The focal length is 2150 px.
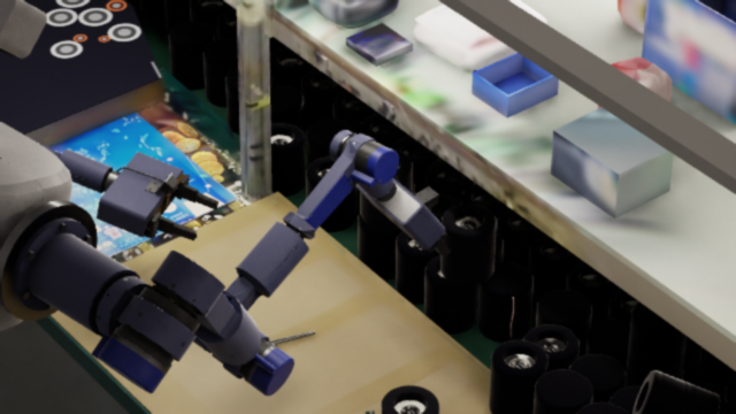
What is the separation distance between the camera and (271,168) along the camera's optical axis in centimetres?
381.7

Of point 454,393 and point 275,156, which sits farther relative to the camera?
point 275,156

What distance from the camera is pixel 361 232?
362.9 centimetres

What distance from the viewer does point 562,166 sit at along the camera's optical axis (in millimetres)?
3164

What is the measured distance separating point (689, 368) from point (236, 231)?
0.837 meters

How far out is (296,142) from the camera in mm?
3811

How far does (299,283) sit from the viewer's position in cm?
361.4

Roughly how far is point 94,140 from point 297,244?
0.940 m

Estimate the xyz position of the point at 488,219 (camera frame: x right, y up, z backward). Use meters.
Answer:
(0.194, -0.019, -3.458)

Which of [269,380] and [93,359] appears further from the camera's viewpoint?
[93,359]

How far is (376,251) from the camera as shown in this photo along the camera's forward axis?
11.903ft

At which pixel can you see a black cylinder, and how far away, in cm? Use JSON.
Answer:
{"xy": [507, 280], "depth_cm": 350.1}

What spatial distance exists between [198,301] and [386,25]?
0.972m

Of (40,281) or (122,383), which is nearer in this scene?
(40,281)

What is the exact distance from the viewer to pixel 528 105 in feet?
10.929

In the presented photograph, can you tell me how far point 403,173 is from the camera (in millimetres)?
3559

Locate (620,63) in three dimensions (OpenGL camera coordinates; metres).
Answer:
(0.384, 0.218, -3.266)

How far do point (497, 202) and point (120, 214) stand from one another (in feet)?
2.196

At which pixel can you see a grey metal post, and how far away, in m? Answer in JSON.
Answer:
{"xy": [255, 36], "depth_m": 3.599}
